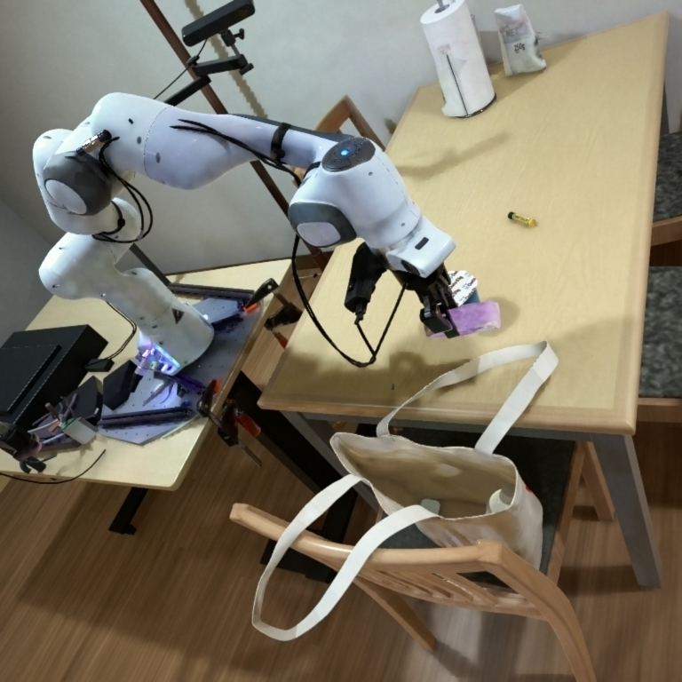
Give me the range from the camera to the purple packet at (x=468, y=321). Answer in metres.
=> 0.90
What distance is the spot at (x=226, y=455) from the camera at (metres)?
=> 2.34
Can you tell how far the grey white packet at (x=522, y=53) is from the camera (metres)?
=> 1.58
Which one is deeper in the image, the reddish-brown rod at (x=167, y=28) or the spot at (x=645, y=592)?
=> reddish-brown rod at (x=167, y=28)
